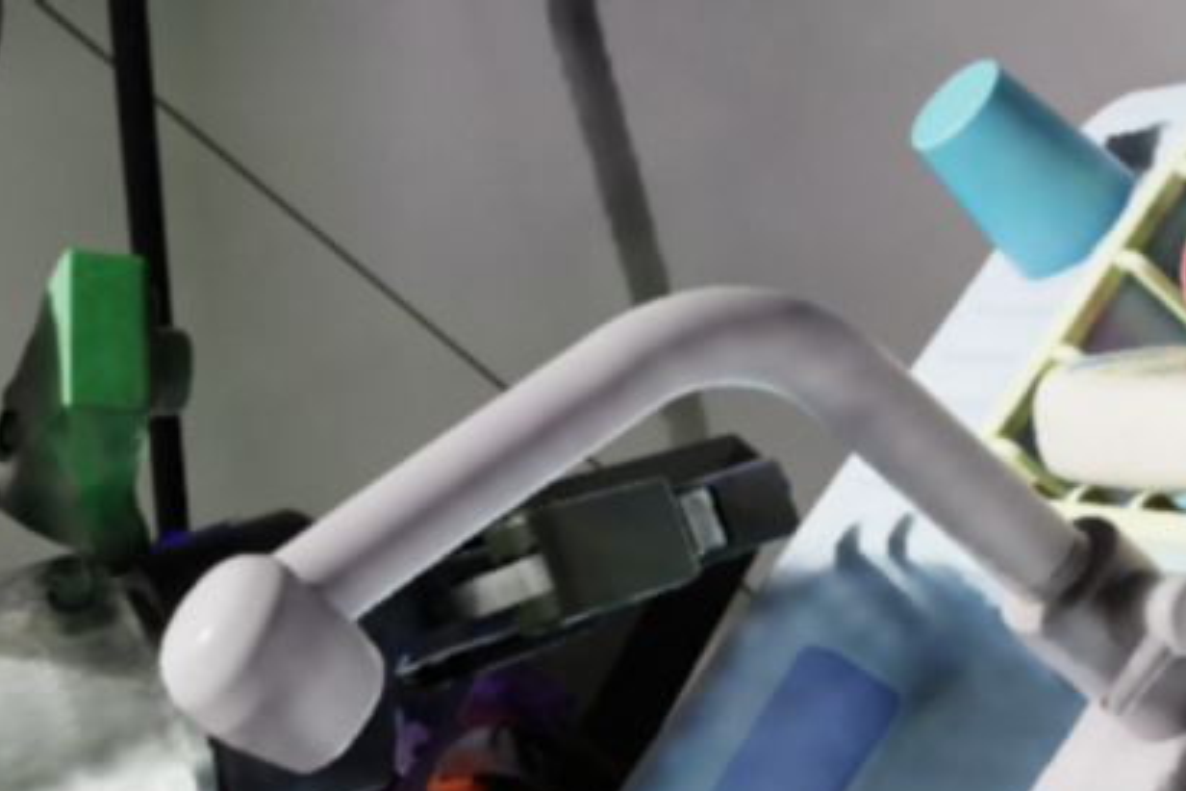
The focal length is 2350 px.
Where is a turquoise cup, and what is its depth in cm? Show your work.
Position in the image: (988, 137)
Endpoints: (929, 101), (1099, 243)
Size in the image = sqrt((1099 - 929)**2 + (243 - 101)**2) = 222 px
True size ~ 6.2 cm
Depth = focal length * true size / size in the image = 2350 * 6.2 / 222 = 65.6 cm
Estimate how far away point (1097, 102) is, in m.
1.508
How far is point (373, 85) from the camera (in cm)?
183.3
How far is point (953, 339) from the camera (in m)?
0.682
